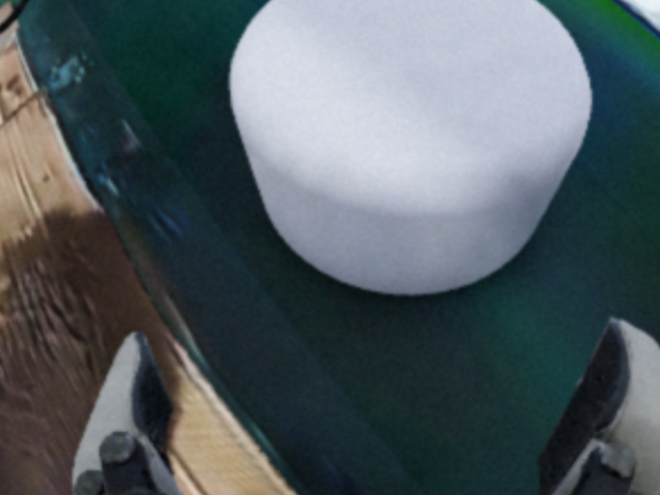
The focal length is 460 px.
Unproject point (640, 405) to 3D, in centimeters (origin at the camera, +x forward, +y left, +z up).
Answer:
(6.7, -5.8, -2.8)

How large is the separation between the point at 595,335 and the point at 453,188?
12.3 centimetres

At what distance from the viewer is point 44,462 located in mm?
187

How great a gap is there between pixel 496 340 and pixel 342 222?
9.6 centimetres

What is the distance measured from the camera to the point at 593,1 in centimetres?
29.8

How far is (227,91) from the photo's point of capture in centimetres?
27.9

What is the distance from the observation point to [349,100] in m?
0.15

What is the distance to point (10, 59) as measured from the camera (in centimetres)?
32.4

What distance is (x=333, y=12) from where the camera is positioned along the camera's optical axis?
0.579 ft

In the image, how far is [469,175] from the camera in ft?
0.46

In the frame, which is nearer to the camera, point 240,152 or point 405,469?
point 405,469

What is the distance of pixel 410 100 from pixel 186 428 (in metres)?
0.16

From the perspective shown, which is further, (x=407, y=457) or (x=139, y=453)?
(x=407, y=457)

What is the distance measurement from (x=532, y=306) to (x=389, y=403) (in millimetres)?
84

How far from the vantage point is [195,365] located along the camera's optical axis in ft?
0.66

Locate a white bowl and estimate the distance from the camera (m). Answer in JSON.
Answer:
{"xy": [383, 64], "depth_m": 0.161}

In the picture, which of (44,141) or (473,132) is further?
(44,141)

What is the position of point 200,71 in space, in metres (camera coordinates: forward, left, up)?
(0.291, 0.090, 0.122)
